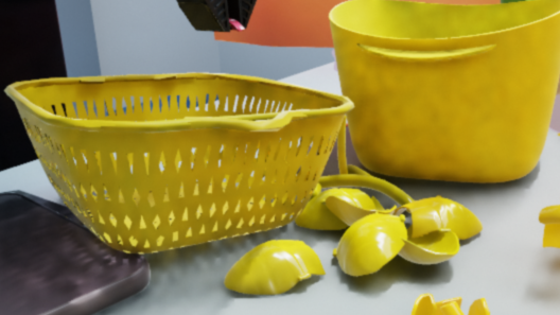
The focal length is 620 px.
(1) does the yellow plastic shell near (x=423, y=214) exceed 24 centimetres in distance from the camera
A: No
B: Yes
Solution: B
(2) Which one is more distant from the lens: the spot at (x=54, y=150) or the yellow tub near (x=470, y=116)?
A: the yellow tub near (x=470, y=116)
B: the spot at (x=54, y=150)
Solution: A
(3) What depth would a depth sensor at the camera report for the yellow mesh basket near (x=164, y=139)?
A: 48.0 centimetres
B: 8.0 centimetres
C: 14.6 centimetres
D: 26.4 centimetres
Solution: D
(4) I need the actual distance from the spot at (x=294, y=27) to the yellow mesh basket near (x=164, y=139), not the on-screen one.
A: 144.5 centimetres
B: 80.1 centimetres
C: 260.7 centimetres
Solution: B
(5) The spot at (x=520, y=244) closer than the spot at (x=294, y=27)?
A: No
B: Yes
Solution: B
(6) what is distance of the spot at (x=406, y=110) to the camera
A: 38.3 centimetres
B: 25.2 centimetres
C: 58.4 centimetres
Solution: A
